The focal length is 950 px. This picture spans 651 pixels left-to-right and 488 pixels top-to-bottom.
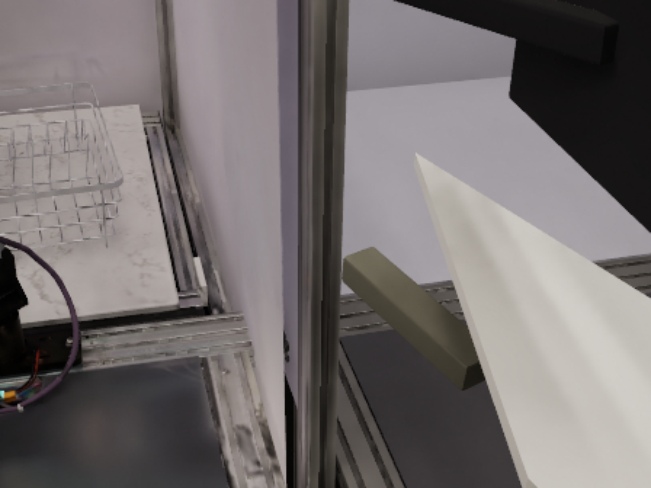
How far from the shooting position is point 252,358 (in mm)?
1243

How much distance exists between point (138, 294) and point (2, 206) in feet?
1.171

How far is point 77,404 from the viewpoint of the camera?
112.4 cm

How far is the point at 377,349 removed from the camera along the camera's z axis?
48.41 inches

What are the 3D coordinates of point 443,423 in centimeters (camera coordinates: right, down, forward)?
(13.9, 21.0, 111.3)

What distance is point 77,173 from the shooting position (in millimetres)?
1638

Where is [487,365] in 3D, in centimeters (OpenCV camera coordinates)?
(9.6, 7.2, 56.8)

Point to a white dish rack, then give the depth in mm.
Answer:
(0, 199), 1320 mm

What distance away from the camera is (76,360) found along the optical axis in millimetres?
1183

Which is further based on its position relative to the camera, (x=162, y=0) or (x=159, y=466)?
(x=162, y=0)

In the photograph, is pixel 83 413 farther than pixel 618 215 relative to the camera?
No

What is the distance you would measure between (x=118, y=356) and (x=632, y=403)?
0.761m

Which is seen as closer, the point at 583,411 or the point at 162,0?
the point at 583,411

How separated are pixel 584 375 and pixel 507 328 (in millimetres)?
56

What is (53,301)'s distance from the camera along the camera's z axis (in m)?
1.313

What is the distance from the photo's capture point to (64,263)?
139.6cm

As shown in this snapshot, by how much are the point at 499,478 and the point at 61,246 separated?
756 millimetres

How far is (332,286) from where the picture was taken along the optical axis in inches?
36.19
